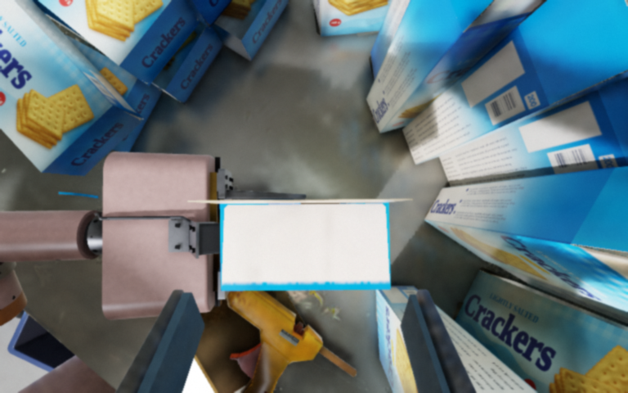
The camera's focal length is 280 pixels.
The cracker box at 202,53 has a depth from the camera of 40 cm.
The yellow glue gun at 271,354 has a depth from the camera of 39 cm.
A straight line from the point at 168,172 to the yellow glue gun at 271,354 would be 30 cm long.
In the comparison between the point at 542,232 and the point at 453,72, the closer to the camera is the point at 542,232.
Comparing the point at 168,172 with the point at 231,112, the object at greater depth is the point at 231,112.
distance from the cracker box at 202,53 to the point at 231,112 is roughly 9 cm
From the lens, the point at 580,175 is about 20 cm away.
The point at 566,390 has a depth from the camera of 24 cm.
